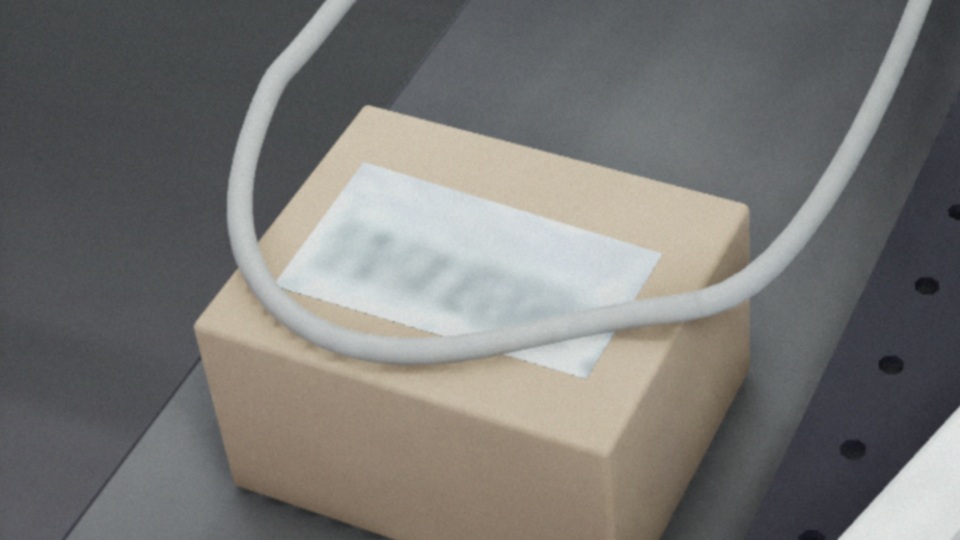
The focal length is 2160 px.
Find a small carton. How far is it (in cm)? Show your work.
Position in the image: (663, 392)
Opposite edges: (213, 401), (715, 430)
Size in the image = √((715 - 213)² + (430 - 401)²) = 503 px
True size ≈ 10.5 cm
Distance from the camera = focal length × true size / size in the image = 2160 × 10.5 / 503 = 45.1 cm
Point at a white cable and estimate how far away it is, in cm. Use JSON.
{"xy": [693, 305], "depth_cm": 41.7}
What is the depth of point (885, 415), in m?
0.452
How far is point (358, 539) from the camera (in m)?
0.454
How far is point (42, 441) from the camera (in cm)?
144.1
